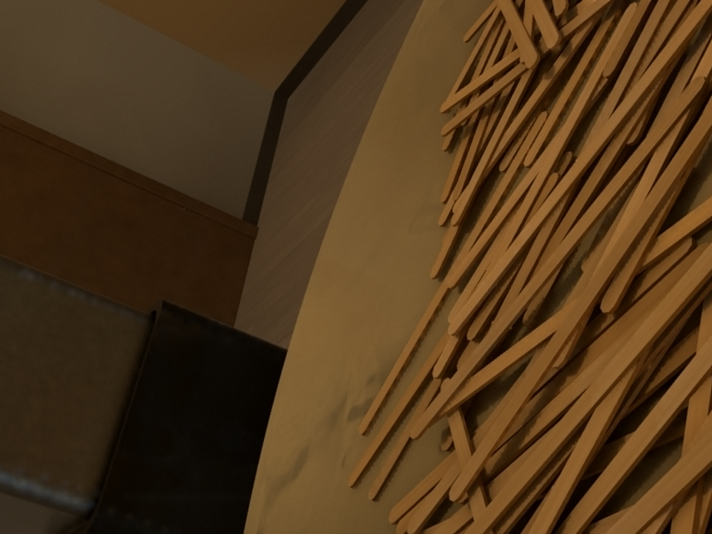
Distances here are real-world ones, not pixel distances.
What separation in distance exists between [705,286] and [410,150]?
0.743 feet

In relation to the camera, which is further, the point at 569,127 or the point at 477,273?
the point at 477,273

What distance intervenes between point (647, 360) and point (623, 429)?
0.020 meters

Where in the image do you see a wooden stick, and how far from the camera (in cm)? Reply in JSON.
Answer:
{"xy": [571, 122], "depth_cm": 29.7}

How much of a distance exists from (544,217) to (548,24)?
0.271 ft

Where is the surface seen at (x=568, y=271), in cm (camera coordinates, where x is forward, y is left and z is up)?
(27.5, -6.4, -0.1)

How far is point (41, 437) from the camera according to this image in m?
0.460

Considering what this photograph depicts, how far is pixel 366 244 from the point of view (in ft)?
1.388

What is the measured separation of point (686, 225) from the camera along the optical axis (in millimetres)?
232

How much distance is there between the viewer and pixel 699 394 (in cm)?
20.2

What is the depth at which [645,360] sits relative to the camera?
0.717 feet

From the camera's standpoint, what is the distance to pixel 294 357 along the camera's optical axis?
446 millimetres

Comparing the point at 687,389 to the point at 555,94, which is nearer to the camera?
the point at 687,389

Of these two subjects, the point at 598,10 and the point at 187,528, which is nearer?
the point at 598,10

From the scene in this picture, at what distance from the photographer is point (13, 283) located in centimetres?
48.4

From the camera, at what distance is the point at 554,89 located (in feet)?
1.061

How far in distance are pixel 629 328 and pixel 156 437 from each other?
0.312 meters

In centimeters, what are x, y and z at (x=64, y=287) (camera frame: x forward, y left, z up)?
(49.9, 16.2, -1.1)
